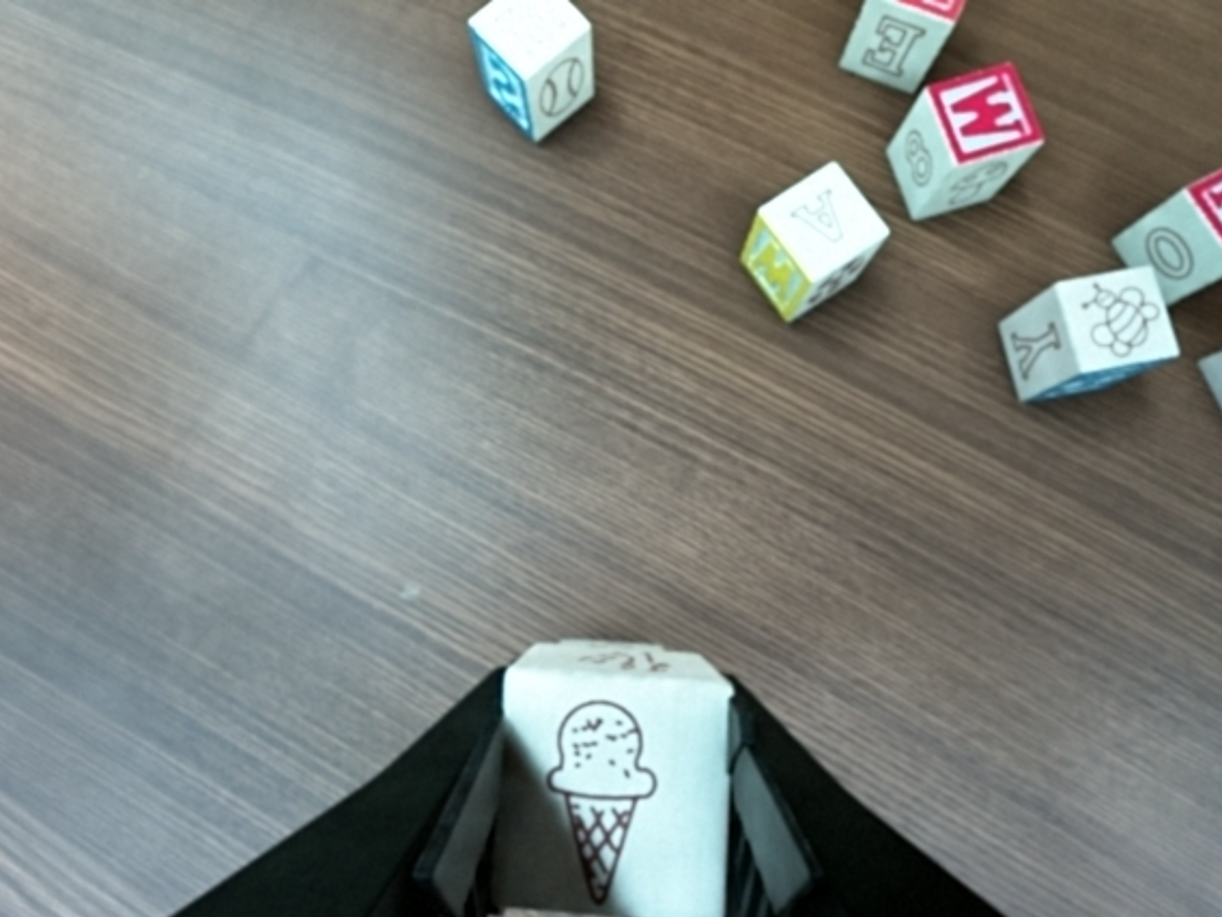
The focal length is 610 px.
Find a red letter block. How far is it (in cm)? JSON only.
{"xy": [971, 119], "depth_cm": 19.9}
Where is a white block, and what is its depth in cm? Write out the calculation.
Position in the image: (584, 808)
Endpoints: (605, 916), (624, 648)
Size in the image = √((624 - 605)² + (916 - 648)²) = 269 px
Real size ≈ 3.7 cm
Depth = focal length × real size / size in the image = 610 × 3.7 / 269 = 8.4 cm
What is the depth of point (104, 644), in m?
0.220
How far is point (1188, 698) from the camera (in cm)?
20.4
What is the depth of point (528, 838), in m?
0.078
